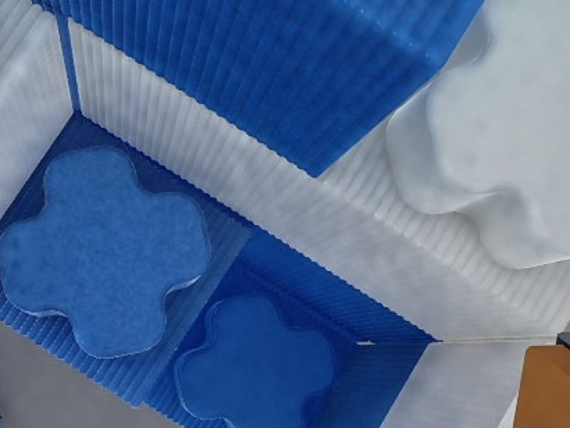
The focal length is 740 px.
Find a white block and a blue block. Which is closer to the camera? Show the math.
White block: pixel (480, 179), depth ≈ 33.4 cm
Blue block: pixel (88, 214), depth ≈ 46.9 cm
Compare the depths: 33.4 < 46.9
Closer to the camera: white block
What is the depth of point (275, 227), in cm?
50.3
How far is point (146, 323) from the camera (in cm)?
46.9
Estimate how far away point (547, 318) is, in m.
0.39
